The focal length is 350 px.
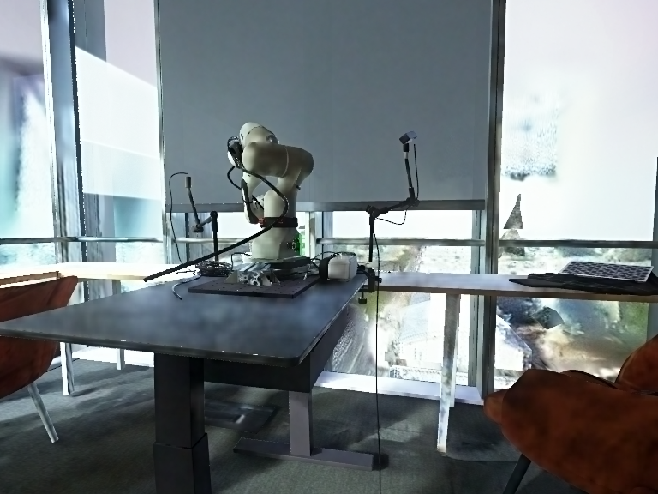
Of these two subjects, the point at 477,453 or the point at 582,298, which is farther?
the point at 477,453

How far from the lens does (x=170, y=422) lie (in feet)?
2.144

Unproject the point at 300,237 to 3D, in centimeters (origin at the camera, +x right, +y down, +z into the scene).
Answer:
(-9.9, -3.1, 119.2)

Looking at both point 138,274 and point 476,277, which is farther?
point 138,274

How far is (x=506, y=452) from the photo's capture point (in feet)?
4.999

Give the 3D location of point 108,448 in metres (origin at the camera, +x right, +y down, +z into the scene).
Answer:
(-0.991, 0.906, 1.556)

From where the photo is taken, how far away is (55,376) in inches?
90.64

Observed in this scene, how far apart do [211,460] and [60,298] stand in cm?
95.5

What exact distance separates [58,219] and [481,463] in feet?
9.992

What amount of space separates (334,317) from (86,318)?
501mm

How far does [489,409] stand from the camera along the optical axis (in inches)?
42.99

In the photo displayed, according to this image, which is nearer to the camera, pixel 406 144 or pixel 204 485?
pixel 204 485

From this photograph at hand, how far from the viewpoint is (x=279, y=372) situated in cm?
71.2

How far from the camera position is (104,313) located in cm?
73.2

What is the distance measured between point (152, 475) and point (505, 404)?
1360 millimetres

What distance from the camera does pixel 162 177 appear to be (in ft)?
7.663

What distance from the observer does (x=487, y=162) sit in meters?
1.847
